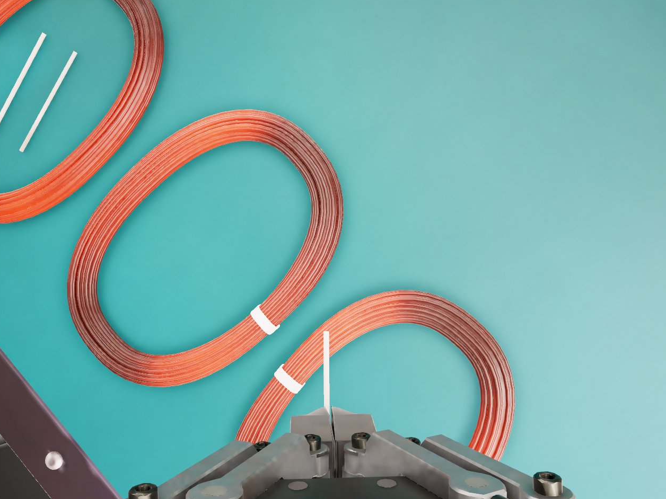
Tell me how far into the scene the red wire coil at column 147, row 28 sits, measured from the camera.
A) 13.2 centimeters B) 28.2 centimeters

B

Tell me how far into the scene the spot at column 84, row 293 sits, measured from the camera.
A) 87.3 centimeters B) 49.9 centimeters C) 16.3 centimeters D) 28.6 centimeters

D

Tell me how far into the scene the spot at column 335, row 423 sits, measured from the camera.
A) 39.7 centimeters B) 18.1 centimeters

B

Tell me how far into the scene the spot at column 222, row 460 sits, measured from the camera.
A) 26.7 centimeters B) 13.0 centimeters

B

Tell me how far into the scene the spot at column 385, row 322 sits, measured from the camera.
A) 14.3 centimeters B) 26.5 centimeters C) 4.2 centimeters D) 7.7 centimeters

B

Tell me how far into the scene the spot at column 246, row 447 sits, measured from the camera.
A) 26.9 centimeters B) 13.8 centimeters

B

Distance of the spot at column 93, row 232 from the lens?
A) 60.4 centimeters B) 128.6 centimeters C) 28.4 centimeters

C

